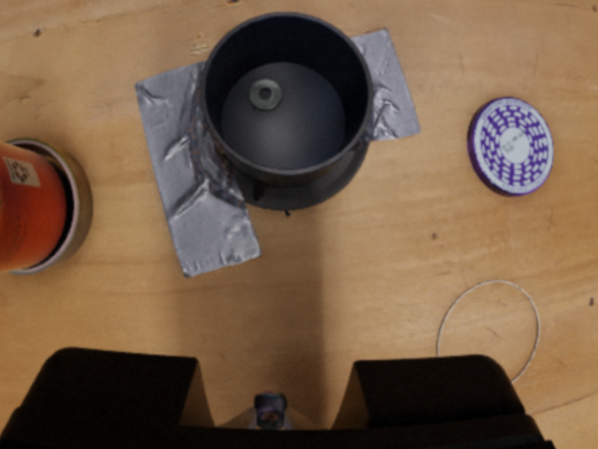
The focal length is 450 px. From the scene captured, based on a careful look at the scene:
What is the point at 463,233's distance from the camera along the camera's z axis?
27.2 centimetres

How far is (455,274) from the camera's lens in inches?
10.70

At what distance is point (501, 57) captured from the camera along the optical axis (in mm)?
274

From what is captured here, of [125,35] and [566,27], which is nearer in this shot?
[125,35]

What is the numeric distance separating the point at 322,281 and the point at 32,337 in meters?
0.194

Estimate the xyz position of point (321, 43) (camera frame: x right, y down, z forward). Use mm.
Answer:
(12, -93, 218)

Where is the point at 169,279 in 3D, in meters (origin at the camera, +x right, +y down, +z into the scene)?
(-0.078, 0.033, 0.259)

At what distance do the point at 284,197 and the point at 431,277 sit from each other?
104 millimetres

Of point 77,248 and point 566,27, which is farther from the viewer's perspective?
point 566,27

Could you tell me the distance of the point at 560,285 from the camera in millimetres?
278

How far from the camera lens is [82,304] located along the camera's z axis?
25.4cm

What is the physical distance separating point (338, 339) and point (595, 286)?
200 mm

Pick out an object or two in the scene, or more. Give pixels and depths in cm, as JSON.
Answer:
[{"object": "tape roll", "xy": [82, 188], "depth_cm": 24.0}, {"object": "dark grey holder", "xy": [292, 161], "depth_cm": 26.0}, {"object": "washer", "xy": [271, 84], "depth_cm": 25.5}]

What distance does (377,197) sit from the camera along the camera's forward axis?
0.878 feet

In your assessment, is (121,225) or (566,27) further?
(566,27)

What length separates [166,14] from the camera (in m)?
0.257

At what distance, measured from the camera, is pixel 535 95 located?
276 mm

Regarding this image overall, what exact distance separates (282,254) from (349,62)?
0.116 metres
